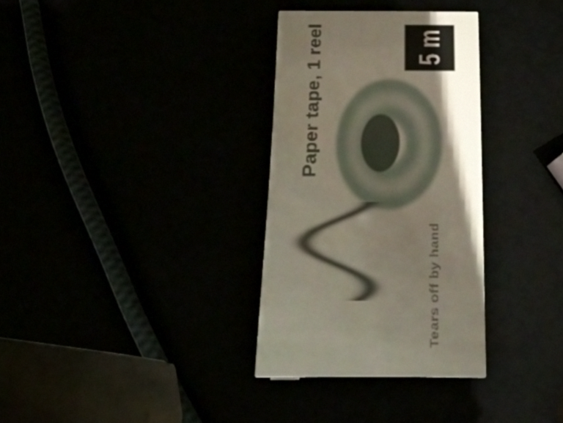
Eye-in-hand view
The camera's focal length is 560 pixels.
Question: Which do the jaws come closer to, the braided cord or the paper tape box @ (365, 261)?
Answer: Go with the paper tape box.

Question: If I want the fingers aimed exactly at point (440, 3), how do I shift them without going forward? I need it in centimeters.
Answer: I'd say 2.4 centimetres to the right and 5.0 centimetres up.

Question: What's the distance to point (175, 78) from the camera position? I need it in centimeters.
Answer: The camera is 15.1 centimetres from point (175, 78).

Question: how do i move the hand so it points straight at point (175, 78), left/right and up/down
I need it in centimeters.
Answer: 4.8 centimetres to the left and 3.2 centimetres up.

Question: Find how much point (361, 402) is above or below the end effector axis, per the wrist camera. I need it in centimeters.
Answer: Estimate: 3.4 centimetres down.

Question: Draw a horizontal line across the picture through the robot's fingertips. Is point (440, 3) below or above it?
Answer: Point (440, 3) appears above the robot's fingertips in the picture.

